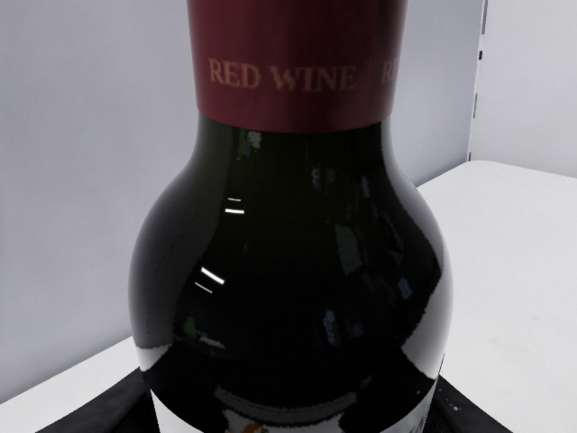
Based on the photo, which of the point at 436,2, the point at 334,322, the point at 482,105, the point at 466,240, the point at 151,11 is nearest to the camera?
the point at 334,322

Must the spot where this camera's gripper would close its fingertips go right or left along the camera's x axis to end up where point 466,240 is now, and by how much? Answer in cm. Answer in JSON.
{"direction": "right", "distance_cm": 18.6}

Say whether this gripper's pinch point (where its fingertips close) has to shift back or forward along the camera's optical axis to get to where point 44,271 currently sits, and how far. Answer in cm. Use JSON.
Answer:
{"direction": "forward", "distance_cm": 18.2}

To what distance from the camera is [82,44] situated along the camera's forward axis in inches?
10.66

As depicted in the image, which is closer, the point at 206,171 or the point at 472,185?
the point at 206,171

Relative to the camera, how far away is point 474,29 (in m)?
0.55

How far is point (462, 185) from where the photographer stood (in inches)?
21.58

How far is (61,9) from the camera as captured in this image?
0.847 feet

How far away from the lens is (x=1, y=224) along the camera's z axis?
0.899ft

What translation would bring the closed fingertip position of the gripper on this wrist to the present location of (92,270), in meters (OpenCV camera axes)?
(-0.154, -0.006, 0.203)

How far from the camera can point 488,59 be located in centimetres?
56.8

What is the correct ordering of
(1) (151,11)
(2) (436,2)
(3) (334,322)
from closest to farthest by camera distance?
1. (3) (334,322)
2. (1) (151,11)
3. (2) (436,2)

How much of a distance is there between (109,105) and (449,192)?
417mm

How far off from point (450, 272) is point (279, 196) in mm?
33

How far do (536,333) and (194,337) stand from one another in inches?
12.95

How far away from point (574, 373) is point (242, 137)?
1.039 ft

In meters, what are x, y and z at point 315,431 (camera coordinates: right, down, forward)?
(0.004, 0.030, 0.057)

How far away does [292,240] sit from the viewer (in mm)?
54

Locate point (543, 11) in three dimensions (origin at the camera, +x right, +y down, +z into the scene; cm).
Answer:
(31.2, -25.1, 50.3)

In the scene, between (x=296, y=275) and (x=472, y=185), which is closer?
(x=296, y=275)

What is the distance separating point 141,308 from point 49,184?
0.27 meters

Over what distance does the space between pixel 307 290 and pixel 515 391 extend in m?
0.28

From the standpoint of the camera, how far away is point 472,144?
62.7cm

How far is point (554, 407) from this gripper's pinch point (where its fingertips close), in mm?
224

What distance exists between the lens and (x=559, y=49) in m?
0.51

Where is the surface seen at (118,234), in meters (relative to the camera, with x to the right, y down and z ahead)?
(-0.135, 0.015, 0.326)
